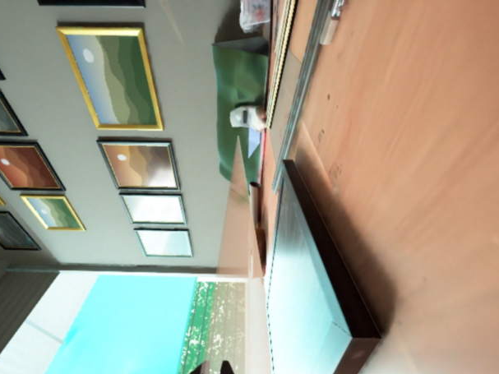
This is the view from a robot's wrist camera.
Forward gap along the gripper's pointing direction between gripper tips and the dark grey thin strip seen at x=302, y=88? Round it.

14 cm

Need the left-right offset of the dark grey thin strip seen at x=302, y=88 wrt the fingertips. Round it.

Right by 9 cm

